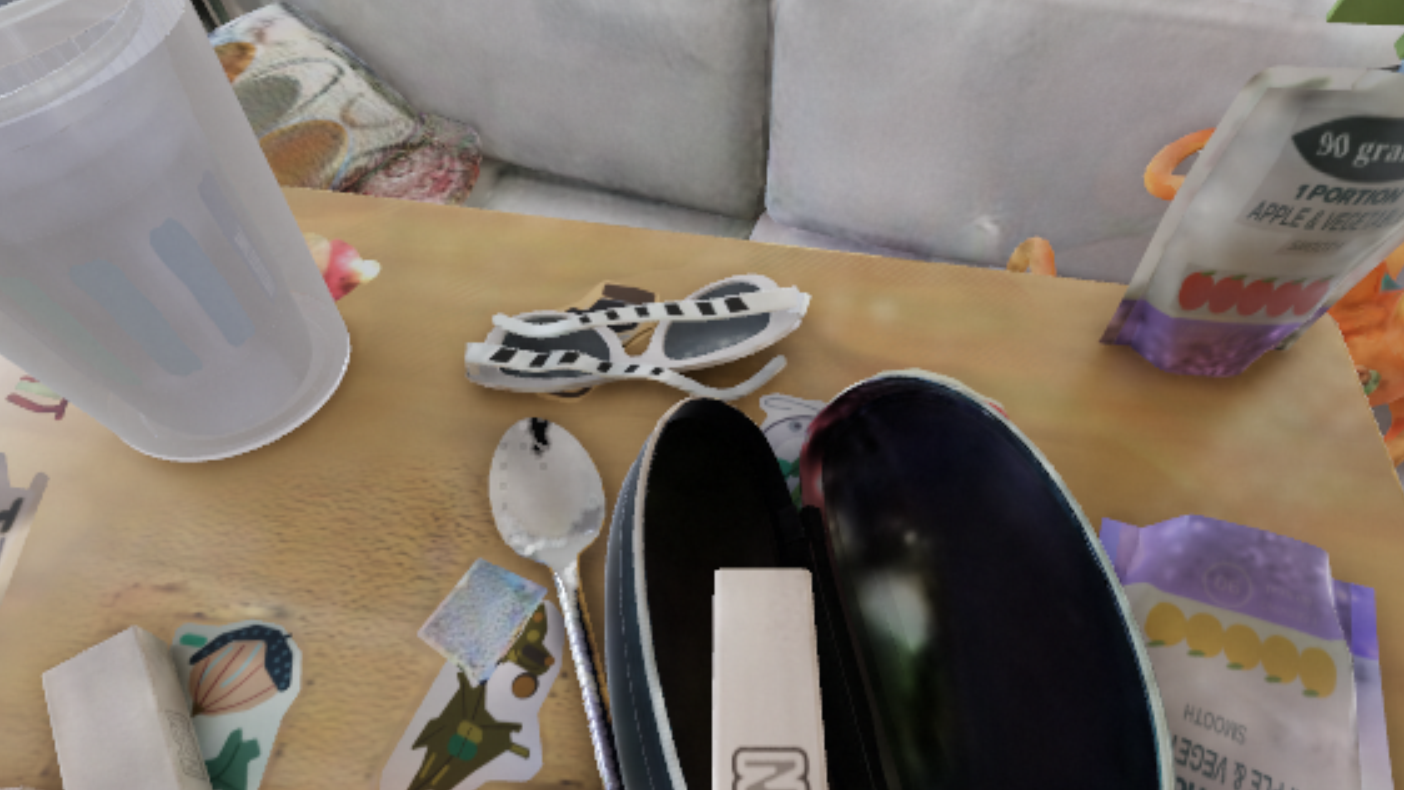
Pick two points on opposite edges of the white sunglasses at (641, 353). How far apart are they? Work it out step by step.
Actual size ≈ 12.3 cm
Edge pixels: (470, 382), (799, 327)
Apparent size = √((799 − 470)² + (382 − 327)²) = 334 px
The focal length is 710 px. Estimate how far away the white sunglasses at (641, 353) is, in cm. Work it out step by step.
Distance from the camera = focal length × actual size / apparent size = 710 × 12.3 / 334 = 26.1 cm
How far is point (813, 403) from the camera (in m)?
0.262
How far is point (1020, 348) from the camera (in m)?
0.277
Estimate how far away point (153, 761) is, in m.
0.180
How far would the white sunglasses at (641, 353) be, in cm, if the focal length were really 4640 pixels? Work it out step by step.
Distance from the camera = focal length × actual size / apparent size = 4640 × 12.3 / 334 = 170.9 cm
